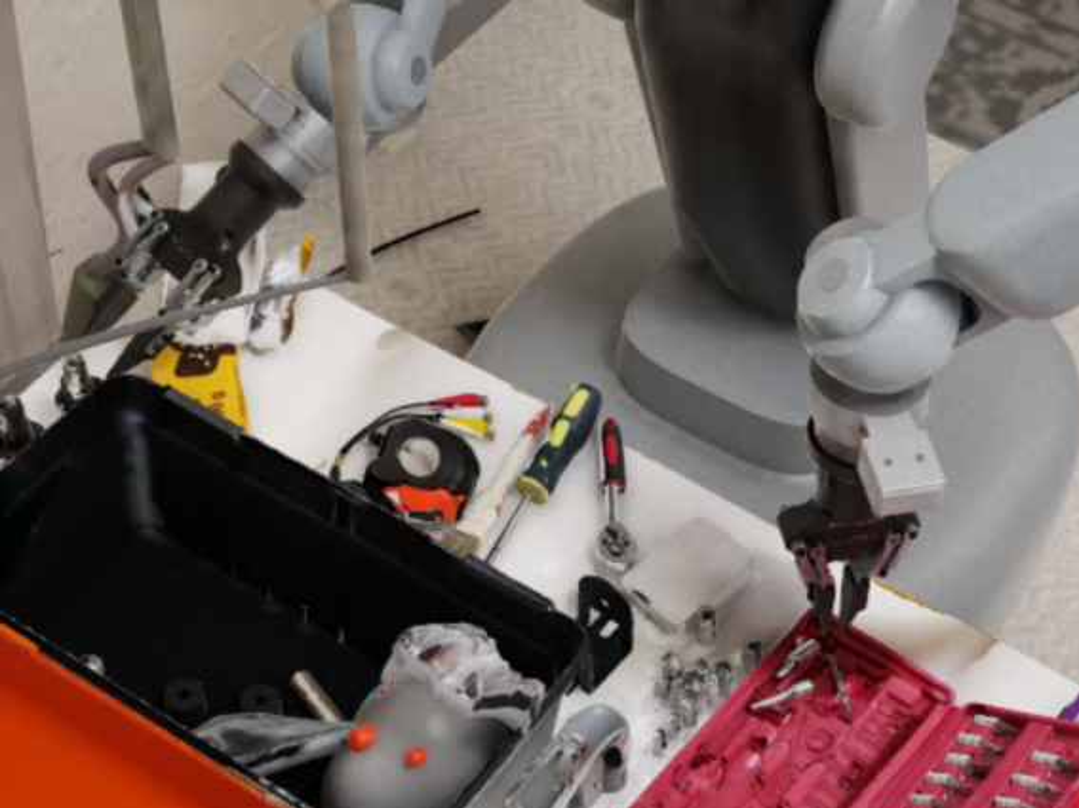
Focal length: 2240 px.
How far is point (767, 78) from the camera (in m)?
1.625
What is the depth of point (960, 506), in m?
2.004
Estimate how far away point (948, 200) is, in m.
1.277
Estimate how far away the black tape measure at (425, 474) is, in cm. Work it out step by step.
Real span ≈ 7.7 cm
Edges: (376, 455), (473, 492)
Span in the image = √((473 - 376)² + (492 - 455)²) = 104 px
Distance from the camera = focal length · real span / span in the image = 2240 · 7.7 / 104 = 165.8 cm
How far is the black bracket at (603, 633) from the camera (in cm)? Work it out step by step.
Real span ≈ 7.7 cm
Edges: (597, 688), (609, 583)
Span in the image = √((609 - 597)² + (688 - 583)²) = 106 px
Distance from the camera = focal length · real span / span in the image = 2240 · 7.7 / 106 = 162.7 cm
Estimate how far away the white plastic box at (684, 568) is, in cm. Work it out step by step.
Real span ≈ 6.5 cm
Edges: (659, 543), (721, 605)
Span in the image = √((721 - 659)² + (605 - 543)²) = 88 px
Distance from the camera = focal length · real span / span in the image = 2240 · 6.5 / 88 = 165.5 cm
